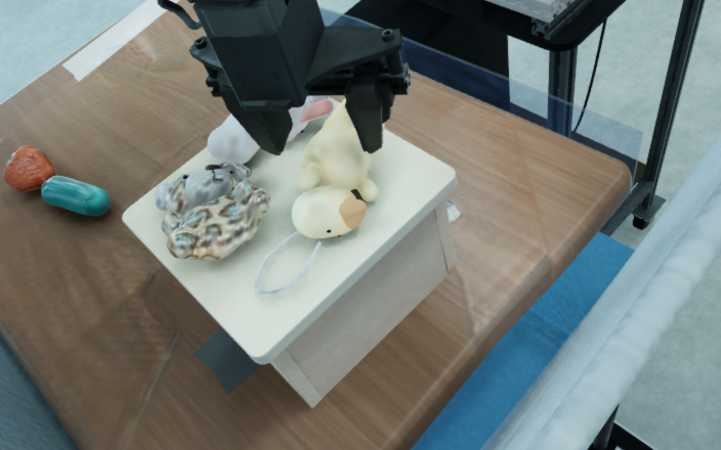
### Now determine: the strawberry at (17, 174) or the yellow toy at (330, 212), which is farther from the camera?
a) the yellow toy
b) the strawberry
b) the strawberry

### Which has the lower depth value, the spot at (672, 144) or the teal capsule at (75, 191)?
a) the teal capsule at (75, 191)
b) the spot at (672, 144)
a) the teal capsule at (75, 191)

### what is distance of the leopard plush toy at (234, 204) to the camera
a) 542 mm
b) 324 mm
b) 324 mm

### Estimate the distance between the camera and the spot at (154, 381).
a) 416 mm
b) 1185 mm
c) 702 mm
a) 416 mm

### Estimate how far from the lens the spot at (77, 293) is.
a) 853 mm
b) 479 mm
b) 479 mm

